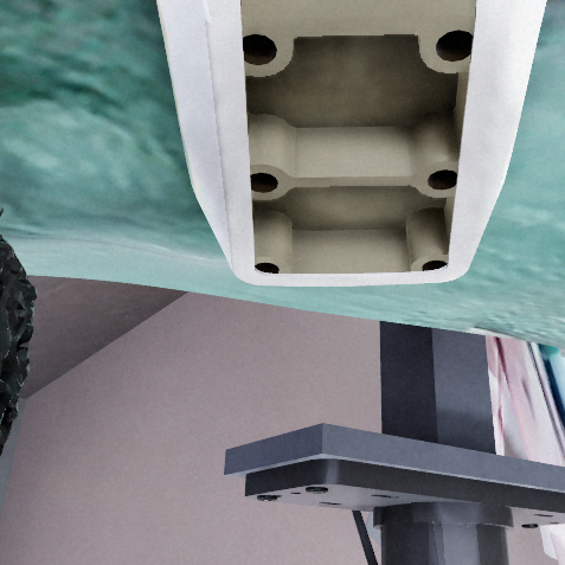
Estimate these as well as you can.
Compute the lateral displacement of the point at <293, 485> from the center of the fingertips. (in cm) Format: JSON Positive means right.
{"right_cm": -1.2}

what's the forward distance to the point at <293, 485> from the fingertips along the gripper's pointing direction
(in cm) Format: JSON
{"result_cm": 8.8}

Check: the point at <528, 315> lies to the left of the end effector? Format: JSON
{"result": false}

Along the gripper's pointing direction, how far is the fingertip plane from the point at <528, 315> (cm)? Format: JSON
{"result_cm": 6.2}

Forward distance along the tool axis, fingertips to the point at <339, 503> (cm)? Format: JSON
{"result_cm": 10.8}

